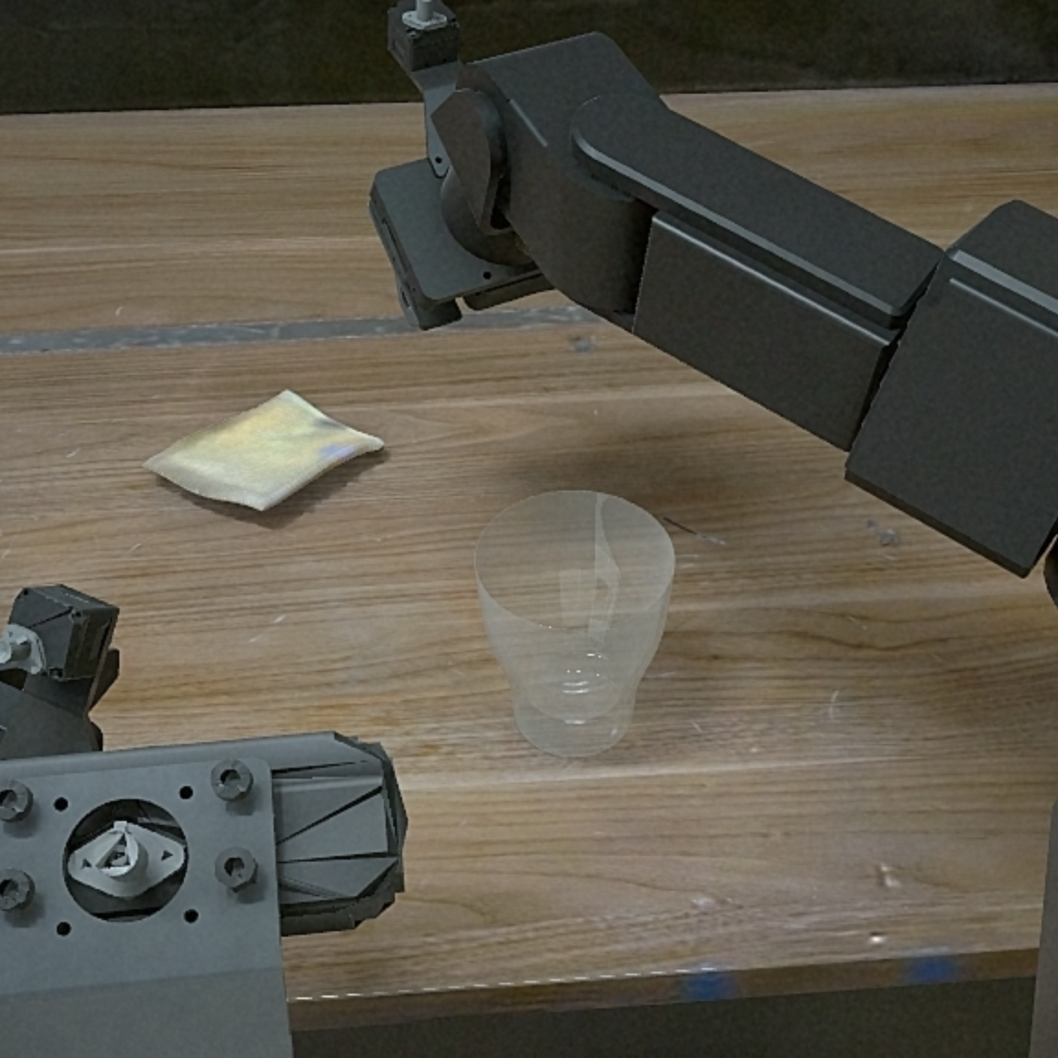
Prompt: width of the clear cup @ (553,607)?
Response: 0.081 m, roughly.

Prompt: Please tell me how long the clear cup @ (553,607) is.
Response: Around 0.126 m, longest side.

